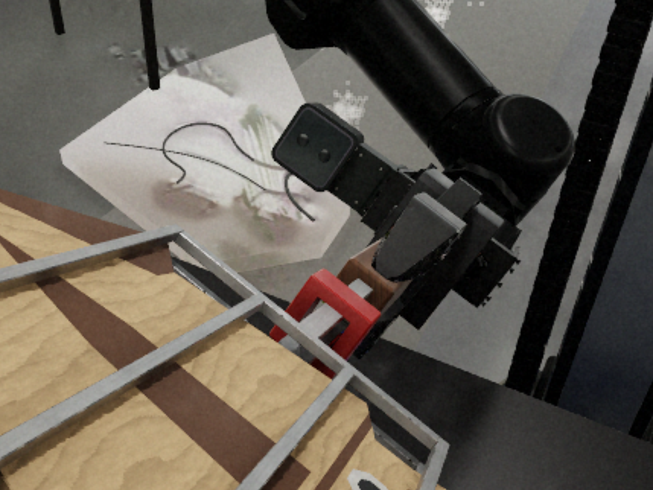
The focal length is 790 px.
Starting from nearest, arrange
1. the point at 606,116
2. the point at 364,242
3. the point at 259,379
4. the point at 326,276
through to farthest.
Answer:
the point at 259,379
the point at 326,276
the point at 606,116
the point at 364,242

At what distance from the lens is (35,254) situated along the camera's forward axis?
201mm

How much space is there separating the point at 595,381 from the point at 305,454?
1003 millimetres

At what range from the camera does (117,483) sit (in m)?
0.152

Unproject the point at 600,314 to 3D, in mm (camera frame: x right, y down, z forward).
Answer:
(360, 91, 1042)

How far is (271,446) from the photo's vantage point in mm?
193

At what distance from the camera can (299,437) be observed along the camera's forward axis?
0.642 ft

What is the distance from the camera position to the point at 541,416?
591mm

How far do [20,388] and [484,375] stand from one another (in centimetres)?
168.6

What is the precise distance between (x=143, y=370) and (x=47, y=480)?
0.134 feet

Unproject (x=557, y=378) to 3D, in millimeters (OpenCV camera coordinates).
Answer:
(334, 192, 1151)

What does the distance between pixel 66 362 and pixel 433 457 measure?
11.1cm

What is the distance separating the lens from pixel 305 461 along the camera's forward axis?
196 millimetres

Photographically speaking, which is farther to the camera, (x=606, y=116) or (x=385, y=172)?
(x=606, y=116)

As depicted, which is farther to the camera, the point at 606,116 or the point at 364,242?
the point at 364,242

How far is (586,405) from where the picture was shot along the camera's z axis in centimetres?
115.2

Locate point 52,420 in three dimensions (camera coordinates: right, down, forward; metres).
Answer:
(-0.051, 0.032, 0.149)

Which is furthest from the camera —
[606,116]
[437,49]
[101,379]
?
[606,116]

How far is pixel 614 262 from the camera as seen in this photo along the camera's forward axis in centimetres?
98.4

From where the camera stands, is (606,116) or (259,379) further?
(606,116)

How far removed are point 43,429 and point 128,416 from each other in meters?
0.027

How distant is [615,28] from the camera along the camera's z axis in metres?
0.811

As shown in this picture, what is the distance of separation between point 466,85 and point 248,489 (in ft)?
1.661
